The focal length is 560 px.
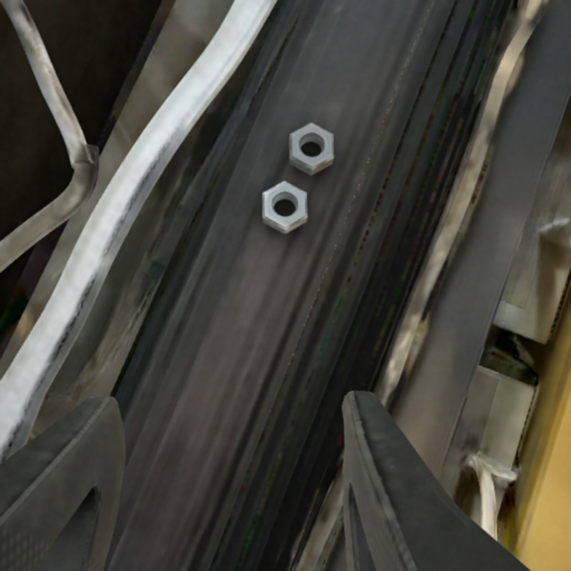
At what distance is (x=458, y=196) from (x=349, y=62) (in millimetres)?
83

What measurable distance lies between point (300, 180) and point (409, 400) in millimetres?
116

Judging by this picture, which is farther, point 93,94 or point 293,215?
point 93,94

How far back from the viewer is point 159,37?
293mm

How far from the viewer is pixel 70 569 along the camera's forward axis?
8.2cm

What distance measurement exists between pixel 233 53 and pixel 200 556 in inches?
7.71

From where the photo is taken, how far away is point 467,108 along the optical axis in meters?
0.282

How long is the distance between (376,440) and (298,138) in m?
0.166

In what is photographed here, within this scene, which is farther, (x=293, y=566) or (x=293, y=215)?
(x=293, y=566)

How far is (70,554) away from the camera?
0.083 metres

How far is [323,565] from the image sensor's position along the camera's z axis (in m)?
0.254

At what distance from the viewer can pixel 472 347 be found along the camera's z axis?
0.885 ft

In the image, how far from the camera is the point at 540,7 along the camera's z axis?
0.949ft

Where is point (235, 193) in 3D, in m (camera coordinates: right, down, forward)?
(-0.021, -0.039, 0.238)

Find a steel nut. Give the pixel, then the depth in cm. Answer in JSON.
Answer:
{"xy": [283, 224], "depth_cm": 21.7}

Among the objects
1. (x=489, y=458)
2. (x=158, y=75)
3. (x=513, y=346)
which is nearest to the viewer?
(x=158, y=75)

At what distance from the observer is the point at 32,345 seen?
19.7 cm

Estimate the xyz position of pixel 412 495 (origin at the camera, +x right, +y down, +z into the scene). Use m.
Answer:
(0.015, 0.024, 0.065)
